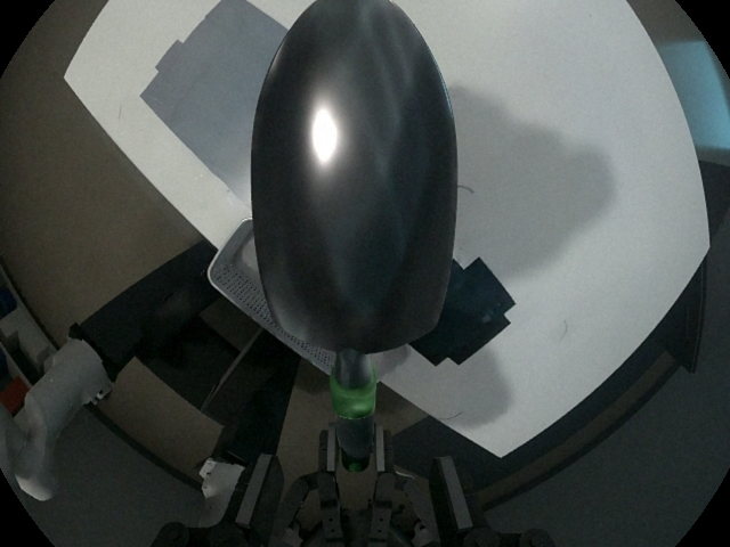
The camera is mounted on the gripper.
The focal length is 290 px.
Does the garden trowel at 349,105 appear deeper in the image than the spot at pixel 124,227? no
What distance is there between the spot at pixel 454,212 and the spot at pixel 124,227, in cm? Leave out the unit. 158.2
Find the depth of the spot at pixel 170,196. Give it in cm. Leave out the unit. 30.7
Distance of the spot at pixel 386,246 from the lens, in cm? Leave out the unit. 8.9
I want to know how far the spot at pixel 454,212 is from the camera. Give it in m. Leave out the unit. 0.092
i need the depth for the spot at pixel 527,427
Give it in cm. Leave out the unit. 49.6
